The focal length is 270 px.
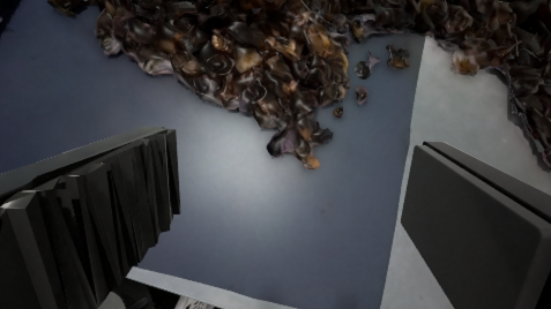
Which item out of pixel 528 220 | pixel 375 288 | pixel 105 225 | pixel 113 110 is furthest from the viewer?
pixel 113 110

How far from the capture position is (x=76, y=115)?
440 mm

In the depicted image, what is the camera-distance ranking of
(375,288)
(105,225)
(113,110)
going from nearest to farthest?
1. (105,225)
2. (375,288)
3. (113,110)

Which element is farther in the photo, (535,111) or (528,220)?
(535,111)

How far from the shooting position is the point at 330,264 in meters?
0.400

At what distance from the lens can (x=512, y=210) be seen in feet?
0.126

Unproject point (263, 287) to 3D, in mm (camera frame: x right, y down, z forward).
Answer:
(-13, 193, 390)

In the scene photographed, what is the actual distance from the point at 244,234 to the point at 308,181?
128 millimetres

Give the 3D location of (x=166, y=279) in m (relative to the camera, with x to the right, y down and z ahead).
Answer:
(-0.146, 0.174, 0.390)

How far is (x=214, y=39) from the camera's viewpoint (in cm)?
42.6

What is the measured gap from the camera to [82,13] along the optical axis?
18.98 inches

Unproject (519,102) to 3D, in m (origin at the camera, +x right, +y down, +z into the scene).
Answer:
(0.473, -0.101, 0.463)

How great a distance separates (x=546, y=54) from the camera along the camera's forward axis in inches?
19.13

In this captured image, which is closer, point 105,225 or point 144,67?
point 105,225

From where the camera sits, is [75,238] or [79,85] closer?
[75,238]

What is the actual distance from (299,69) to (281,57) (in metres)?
0.036

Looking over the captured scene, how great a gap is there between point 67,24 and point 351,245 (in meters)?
0.579

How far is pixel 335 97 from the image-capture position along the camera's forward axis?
1.497 ft

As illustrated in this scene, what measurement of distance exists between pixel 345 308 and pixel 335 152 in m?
0.238

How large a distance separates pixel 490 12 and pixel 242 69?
510 mm

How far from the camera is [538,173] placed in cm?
44.7

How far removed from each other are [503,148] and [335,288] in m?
0.405

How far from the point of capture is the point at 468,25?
1.607ft
